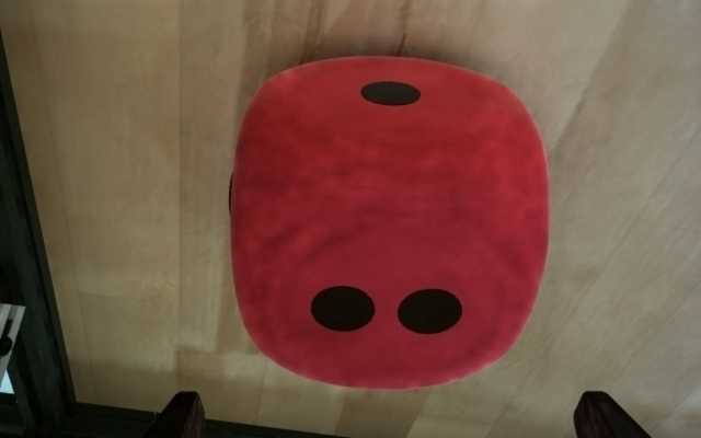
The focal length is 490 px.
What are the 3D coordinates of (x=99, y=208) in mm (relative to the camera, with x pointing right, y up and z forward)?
(-106, 4, 207)

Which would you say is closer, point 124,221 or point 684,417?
point 124,221

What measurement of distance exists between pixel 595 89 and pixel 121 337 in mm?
246

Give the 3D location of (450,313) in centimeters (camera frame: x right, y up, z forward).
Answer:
(2.5, -2.4, 12.4)

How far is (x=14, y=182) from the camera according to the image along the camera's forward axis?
0.629 feet

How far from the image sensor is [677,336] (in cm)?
24.8

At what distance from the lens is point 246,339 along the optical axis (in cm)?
25.5

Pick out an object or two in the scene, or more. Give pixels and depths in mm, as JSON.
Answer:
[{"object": "large red die", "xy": [357, 205], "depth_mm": 106}]

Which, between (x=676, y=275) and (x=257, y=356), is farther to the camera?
(x=257, y=356)

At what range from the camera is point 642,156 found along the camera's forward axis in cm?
18.8

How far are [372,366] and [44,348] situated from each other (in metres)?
0.182

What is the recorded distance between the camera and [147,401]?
28.9 cm

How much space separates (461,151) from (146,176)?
138 millimetres

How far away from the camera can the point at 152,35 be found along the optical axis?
0.164 metres

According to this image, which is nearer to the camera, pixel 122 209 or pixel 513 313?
pixel 513 313

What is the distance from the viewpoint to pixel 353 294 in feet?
0.396

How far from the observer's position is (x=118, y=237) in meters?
0.216

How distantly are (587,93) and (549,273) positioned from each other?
86 mm
